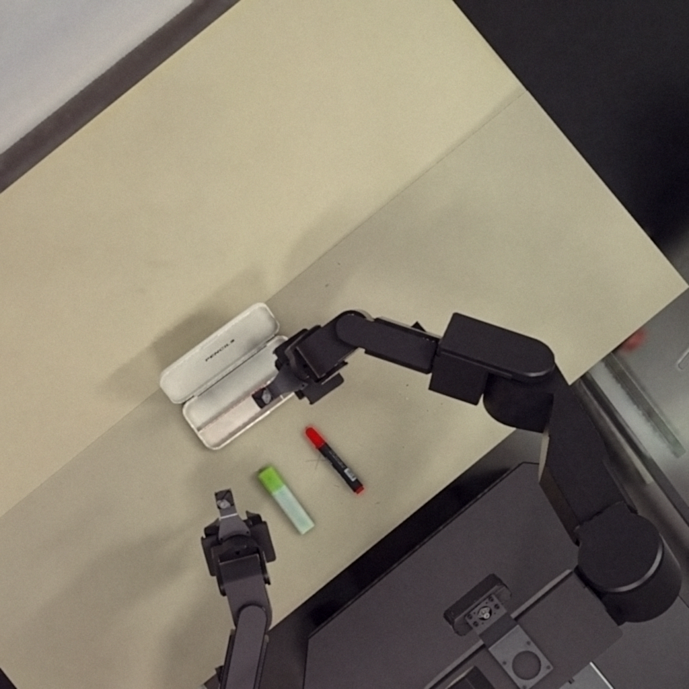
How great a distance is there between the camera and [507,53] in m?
5.135

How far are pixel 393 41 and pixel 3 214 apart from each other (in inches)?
26.17

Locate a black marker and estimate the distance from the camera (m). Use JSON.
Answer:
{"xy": [350, 478], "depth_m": 4.286}

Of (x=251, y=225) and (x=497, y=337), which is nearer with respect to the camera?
(x=497, y=337)

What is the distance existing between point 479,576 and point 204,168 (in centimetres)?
94.8

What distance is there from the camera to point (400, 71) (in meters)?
4.348

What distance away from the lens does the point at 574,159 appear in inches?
170.80

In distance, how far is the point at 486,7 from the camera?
5141mm

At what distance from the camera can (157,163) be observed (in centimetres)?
433.9

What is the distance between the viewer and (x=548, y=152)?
14.236ft

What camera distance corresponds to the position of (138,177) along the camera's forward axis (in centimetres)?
433.7

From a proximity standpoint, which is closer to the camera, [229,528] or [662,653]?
[229,528]

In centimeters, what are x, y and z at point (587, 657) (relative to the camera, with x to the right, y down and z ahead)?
(33.0, 42.5, 378.8)

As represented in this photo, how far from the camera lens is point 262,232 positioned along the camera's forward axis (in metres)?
4.331

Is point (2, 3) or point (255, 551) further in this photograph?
point (255, 551)

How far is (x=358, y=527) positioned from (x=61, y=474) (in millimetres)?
464

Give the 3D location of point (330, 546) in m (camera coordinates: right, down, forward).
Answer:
(-0.021, 0.311, 4.297)

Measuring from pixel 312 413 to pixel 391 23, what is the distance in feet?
2.034
